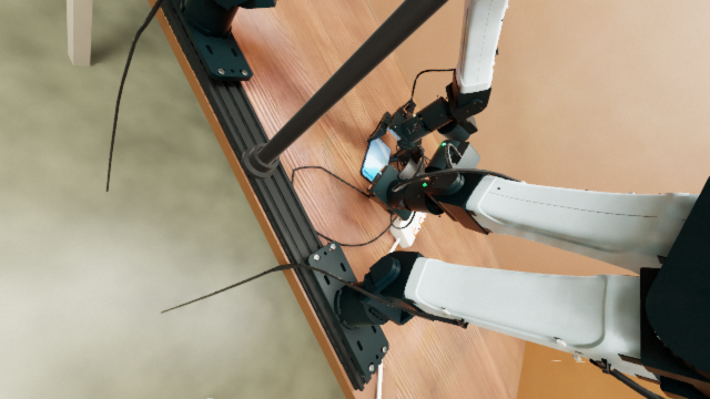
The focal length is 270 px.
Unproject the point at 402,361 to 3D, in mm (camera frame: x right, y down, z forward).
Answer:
(91, 312, 519)

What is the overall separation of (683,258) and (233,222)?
120.5cm

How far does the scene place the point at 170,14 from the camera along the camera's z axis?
42.0 centimetres

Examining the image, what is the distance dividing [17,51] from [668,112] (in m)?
1.885

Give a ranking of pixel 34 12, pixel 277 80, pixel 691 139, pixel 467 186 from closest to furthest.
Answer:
pixel 467 186 < pixel 277 80 < pixel 691 139 < pixel 34 12

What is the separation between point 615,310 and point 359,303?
0.260 metres

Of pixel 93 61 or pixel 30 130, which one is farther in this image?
pixel 93 61

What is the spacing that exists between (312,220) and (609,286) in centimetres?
39.5

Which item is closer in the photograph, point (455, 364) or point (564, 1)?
point (455, 364)

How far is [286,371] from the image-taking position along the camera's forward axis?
3.523ft

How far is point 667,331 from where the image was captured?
148 millimetres

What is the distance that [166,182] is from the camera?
1.016 metres

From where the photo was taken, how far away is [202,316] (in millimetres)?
947

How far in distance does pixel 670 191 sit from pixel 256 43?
43.09 inches

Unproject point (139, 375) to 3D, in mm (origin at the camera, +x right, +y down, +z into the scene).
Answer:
(-632, 515, 792)

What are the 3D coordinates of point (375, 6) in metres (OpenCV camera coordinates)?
(0.079, -0.743, 1.037)

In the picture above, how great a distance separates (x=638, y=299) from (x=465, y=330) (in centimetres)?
61.2

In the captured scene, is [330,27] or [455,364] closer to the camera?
[455,364]

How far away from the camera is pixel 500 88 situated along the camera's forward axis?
34.49 inches

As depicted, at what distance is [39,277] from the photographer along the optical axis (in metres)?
0.727

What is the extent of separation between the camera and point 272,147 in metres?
0.381

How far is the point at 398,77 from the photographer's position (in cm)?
98.6

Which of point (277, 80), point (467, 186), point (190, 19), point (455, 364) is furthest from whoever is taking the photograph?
point (455, 364)
